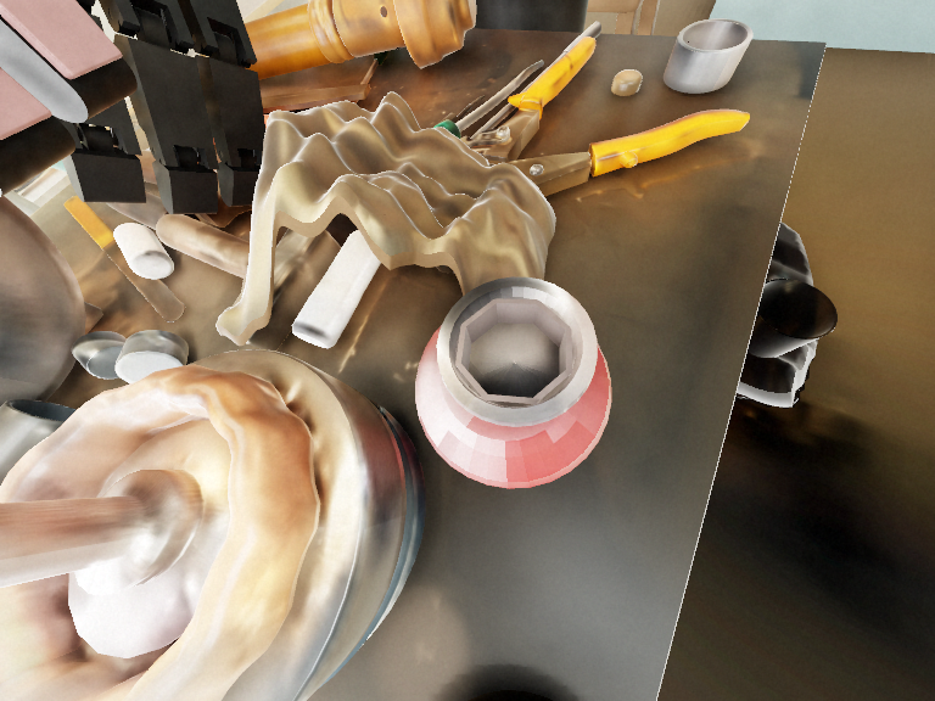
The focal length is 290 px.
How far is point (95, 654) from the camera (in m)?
0.073
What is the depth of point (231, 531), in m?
0.063
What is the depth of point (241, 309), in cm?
15.5
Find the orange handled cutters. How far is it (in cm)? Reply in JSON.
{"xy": [504, 149], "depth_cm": 21.2}
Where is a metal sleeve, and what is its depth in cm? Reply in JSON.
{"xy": [712, 55], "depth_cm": 20.5}
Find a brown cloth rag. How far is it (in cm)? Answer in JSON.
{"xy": [457, 196], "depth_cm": 17.6}
